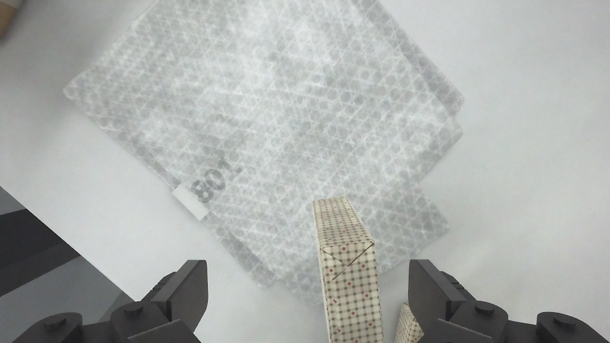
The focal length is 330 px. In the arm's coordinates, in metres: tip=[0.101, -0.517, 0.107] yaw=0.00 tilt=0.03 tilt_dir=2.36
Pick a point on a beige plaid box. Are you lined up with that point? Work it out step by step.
Beige plaid box: at (355, 250)
Going straight down, the gripper lands at: (310, 207)
Gap right in the image ≈ 0.026 m
Gap up in the image ≈ -0.001 m
Image right, in the arm's axes = (cos(yaw), sin(yaw)) = (cos(0.00), sin(0.00)) = (1.000, 0.000)
Image up, in the arm's axes = (-sin(yaw), cos(yaw)) = (0.000, 1.000)
Move = gap right * image right + gap up * image up = 0.026 * (1.000, 0.000) + (-0.001) * (0.000, 1.000) = (0.026, -0.001) m
Goal = tip + move = (0.101, -0.517) + (0.026, -0.001) = (0.127, -0.518) m
Length of the move = sqrt(0.026^2 + (-0.001)^2) = 0.026 m
Lined up (within 0.02 m)? 0.026 >= 0.02, so no
